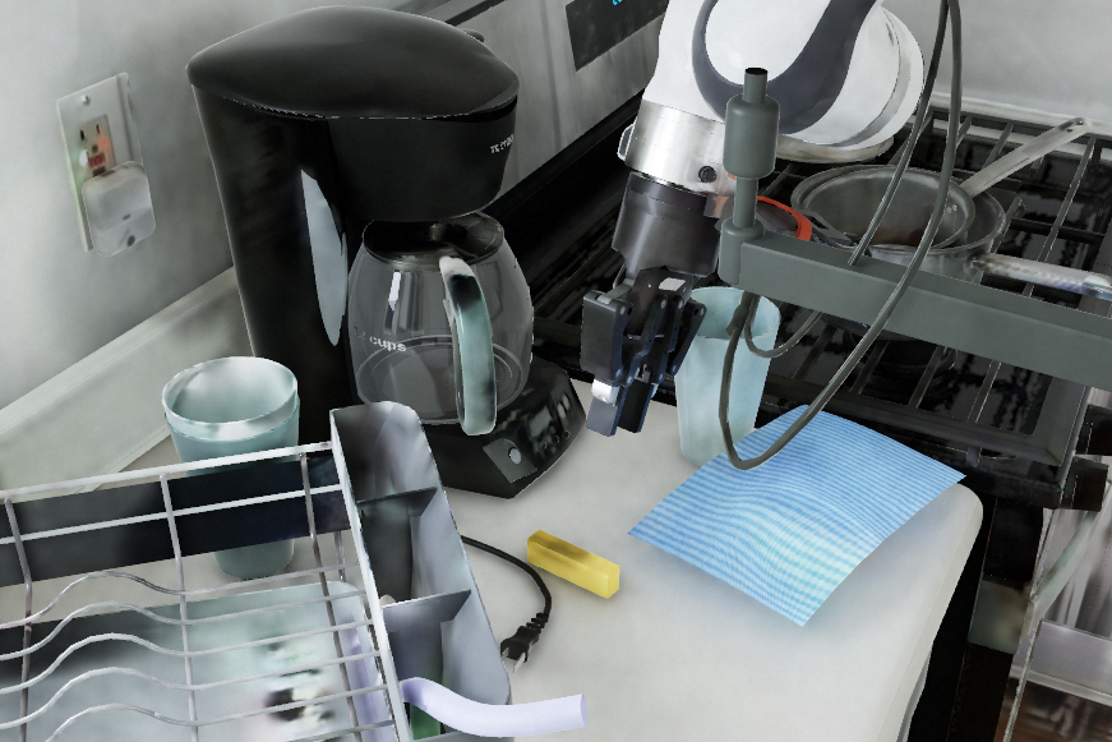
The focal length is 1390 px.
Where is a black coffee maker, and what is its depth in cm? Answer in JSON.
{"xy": [374, 114], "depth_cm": 94.2}
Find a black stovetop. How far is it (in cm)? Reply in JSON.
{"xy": [1062, 404], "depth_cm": 117.5}
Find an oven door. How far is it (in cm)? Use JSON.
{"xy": [986, 689], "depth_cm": 126.8}
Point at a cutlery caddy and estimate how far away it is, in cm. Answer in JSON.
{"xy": [423, 528], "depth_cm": 84.4}
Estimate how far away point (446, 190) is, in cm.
99.5
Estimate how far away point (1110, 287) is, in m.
1.115
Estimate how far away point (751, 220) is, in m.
0.749
